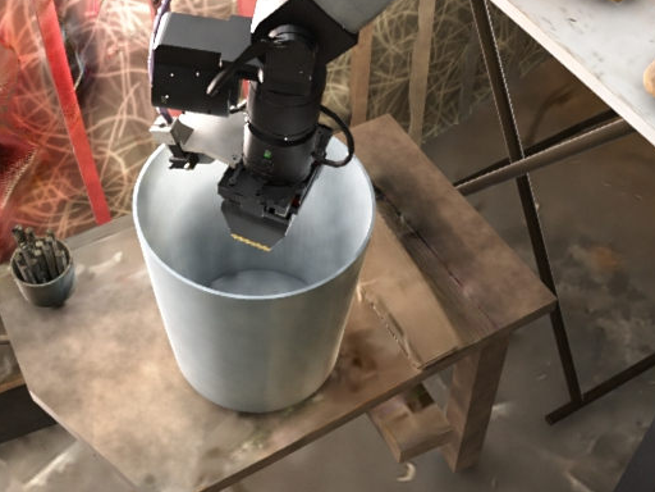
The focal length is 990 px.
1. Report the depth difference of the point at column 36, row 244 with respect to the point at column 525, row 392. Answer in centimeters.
That's about -43.5 cm.
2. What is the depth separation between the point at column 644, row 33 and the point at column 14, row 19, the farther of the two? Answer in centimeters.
About 15.0 cm.
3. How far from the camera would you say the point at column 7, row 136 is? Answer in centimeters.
126.0 cm.
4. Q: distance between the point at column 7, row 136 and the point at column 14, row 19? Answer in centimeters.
Around 18.0 cm, point to point.
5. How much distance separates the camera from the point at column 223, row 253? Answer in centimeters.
Estimated at 107.4 cm.
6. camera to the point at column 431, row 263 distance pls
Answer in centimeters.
Its depth is about 112.1 cm.
